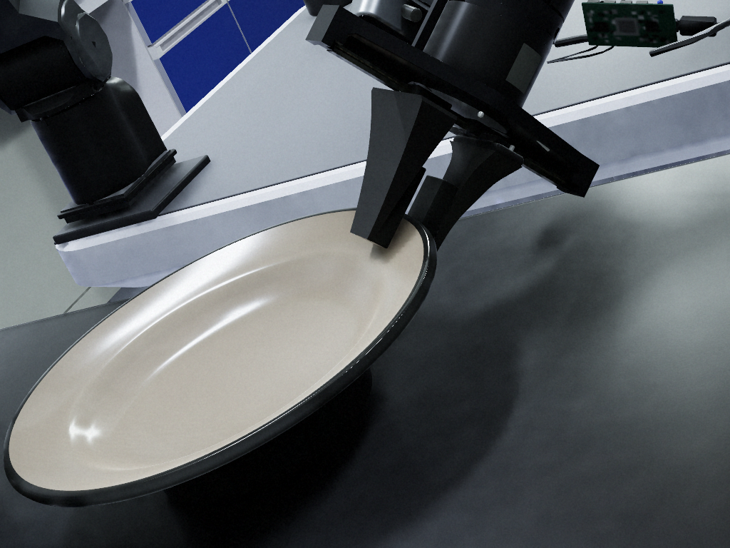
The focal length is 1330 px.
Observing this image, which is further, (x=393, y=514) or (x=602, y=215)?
(x=602, y=215)

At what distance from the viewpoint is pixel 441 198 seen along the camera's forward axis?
658mm

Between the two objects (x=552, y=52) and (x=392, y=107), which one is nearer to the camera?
(x=392, y=107)

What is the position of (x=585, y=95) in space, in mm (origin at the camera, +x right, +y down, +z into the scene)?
(153, -124, 918)

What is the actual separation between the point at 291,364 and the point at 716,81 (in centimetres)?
37.9

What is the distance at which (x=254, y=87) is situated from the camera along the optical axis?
4.436 ft

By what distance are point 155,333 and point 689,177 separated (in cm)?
29.9

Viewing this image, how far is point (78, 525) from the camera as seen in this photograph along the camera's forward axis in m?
0.651

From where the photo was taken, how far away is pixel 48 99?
109.8cm

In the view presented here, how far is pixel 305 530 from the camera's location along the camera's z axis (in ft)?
1.842

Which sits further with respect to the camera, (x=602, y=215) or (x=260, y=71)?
(x=260, y=71)

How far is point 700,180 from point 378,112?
179 mm

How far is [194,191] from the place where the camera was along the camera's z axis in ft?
3.640

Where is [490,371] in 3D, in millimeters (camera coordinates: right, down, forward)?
(59, 45, 616)

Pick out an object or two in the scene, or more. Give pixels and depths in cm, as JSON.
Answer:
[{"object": "beige circular plate", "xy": [159, 374], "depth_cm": 69.0}]

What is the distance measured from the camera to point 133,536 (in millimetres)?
619

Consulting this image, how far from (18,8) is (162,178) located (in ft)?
0.637

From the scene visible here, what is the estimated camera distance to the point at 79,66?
1.075 meters
